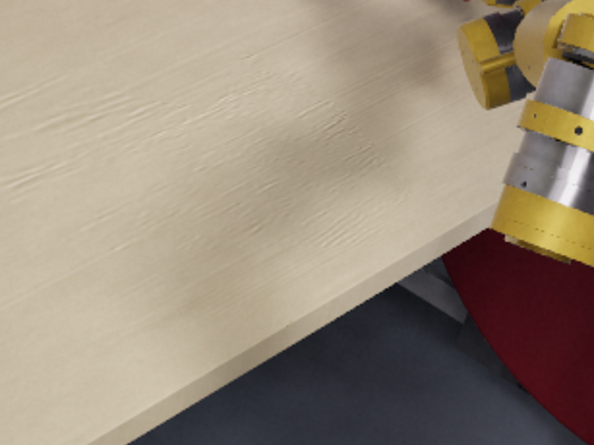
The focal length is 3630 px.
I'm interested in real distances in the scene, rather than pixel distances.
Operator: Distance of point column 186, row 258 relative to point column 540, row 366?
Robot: 1.4 m
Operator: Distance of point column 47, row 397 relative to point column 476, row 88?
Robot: 0.4 m
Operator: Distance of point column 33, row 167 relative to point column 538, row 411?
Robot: 1.4 m
